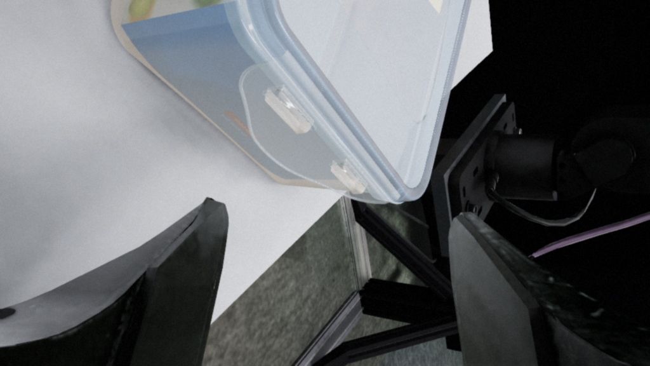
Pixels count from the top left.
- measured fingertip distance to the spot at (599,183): 35.6 centimetres
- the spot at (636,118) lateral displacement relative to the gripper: Right 23.2 centimetres
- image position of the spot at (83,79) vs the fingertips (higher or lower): Higher
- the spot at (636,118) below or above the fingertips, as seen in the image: Above
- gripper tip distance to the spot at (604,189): 37.2 centimetres
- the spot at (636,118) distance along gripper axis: 20.9 centimetres
